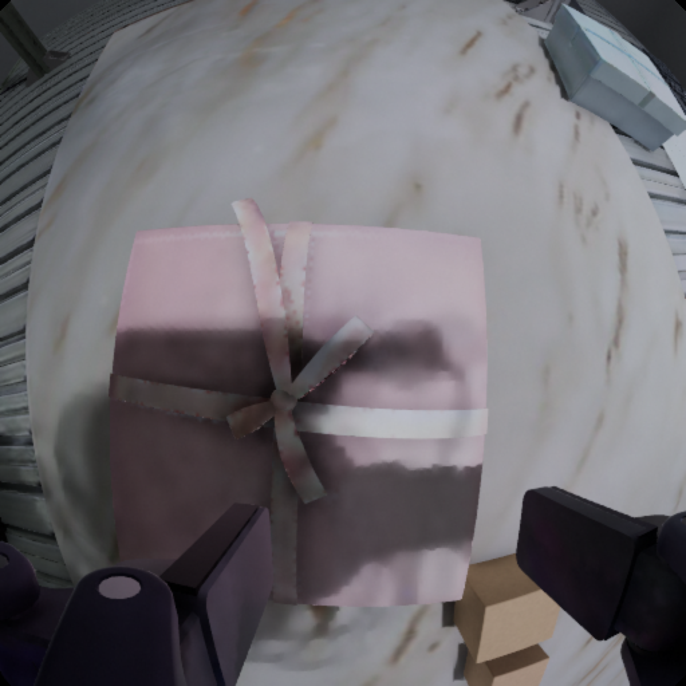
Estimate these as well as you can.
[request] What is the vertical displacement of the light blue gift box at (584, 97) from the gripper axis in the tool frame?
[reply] up: 32.1 cm
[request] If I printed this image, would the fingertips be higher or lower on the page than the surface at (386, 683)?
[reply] higher
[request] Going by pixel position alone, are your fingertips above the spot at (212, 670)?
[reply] yep
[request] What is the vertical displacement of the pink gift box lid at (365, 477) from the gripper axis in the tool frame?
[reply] up: 0.5 cm
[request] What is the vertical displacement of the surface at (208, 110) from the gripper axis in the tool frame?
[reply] up: 26.0 cm
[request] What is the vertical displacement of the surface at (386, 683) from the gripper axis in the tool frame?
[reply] down: 19.7 cm
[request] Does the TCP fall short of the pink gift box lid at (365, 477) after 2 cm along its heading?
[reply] yep
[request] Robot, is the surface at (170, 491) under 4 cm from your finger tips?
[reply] nope
